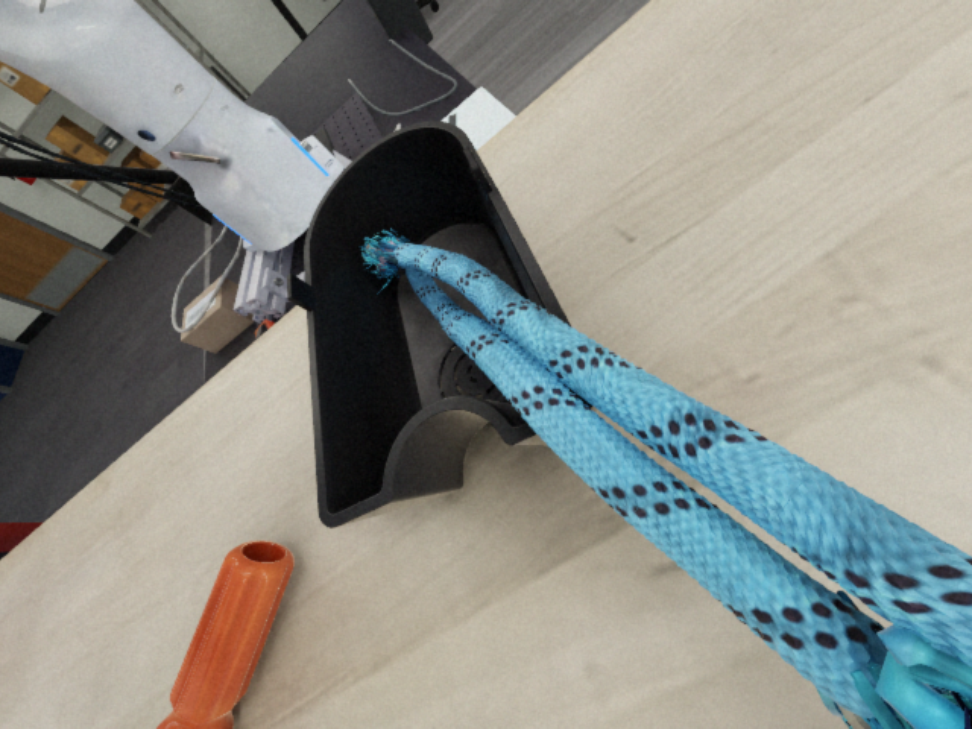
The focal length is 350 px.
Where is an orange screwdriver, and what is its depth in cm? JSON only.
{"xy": [208, 687], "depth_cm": 14.8}
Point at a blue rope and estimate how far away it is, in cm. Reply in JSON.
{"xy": [956, 638], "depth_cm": 3.9}
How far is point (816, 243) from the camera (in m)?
0.13
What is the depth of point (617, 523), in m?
0.13
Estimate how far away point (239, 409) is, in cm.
25.5
